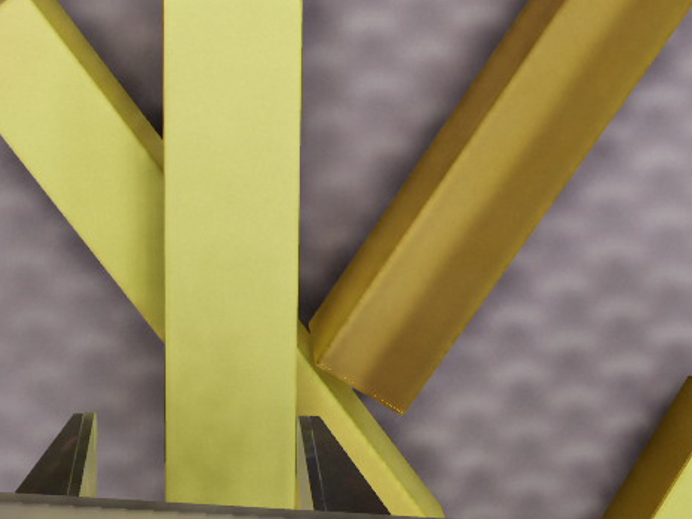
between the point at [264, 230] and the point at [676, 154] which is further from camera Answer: the point at [676, 154]
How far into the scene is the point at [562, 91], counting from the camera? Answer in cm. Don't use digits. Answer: twenty-one centimetres
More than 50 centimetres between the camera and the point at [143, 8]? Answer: no
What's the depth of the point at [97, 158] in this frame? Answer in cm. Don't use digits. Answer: twenty-one centimetres
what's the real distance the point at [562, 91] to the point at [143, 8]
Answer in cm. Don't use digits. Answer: six centimetres
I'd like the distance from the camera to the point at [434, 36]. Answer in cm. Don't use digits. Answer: twenty-two centimetres
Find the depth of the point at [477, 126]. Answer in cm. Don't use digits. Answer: twenty-one centimetres
